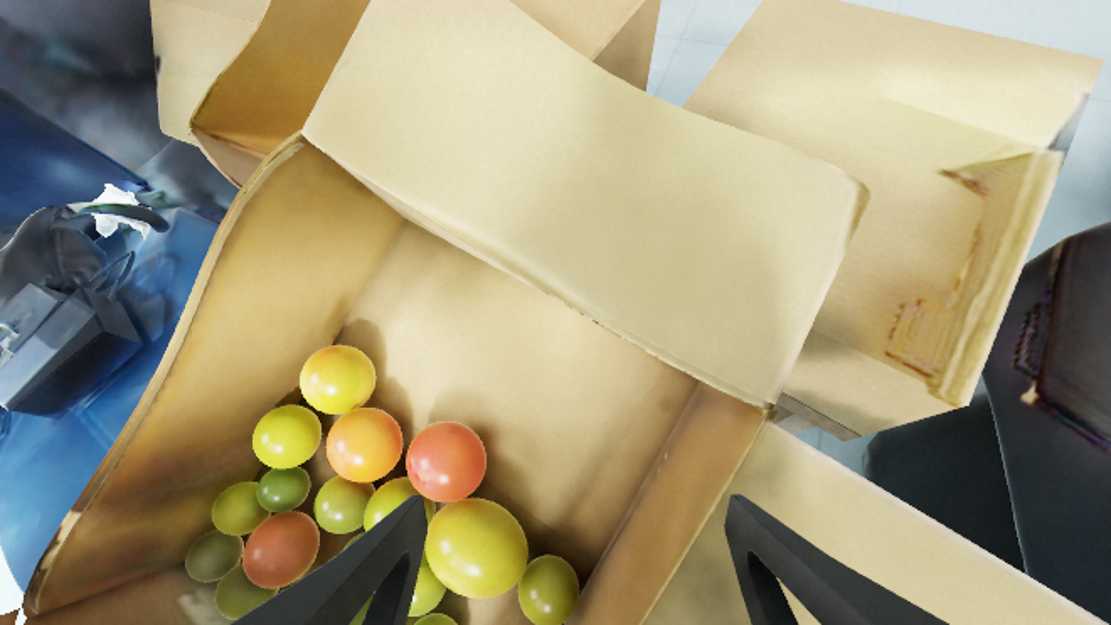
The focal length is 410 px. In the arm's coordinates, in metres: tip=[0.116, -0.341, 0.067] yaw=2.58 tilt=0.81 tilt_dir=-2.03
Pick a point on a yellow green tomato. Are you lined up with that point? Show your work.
Yellow green tomato: at (483, 556)
Where the gripper would land, going straight down: (593, 510)
Gap right in the picture: about -0.063 m
Gap up in the picture: about -0.024 m
Picture right, in the arm's axes = (cos(yaw), sin(yaw)) = (cos(2.58), sin(2.58)) = (-0.846, 0.533)
Picture up, in the arm's axes = (-sin(yaw), cos(yaw)) = (-0.533, -0.846)
Move = gap right * picture right + gap up * picture up = -0.063 * (-0.846, 0.533) + (-0.024) * (-0.533, -0.846) = (0.066, -0.013) m
Goal = tip + move = (0.116, -0.341) + (0.066, -0.013) = (0.182, -0.354) m
Length of the move = sqrt(0.066^2 + (-0.013)^2) = 0.067 m
Lined up (within 0.02 m)? 0.067 >= 0.02, so no
